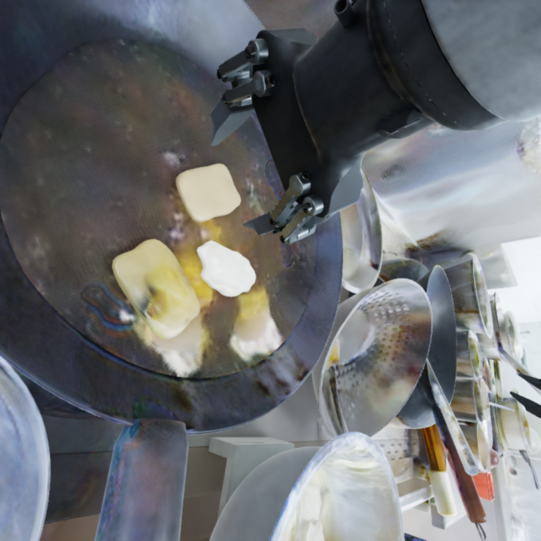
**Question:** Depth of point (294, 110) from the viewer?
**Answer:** approximately 0.149 metres

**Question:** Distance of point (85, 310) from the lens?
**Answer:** approximately 0.199 metres

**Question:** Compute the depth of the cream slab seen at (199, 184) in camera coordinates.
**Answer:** approximately 0.289 metres

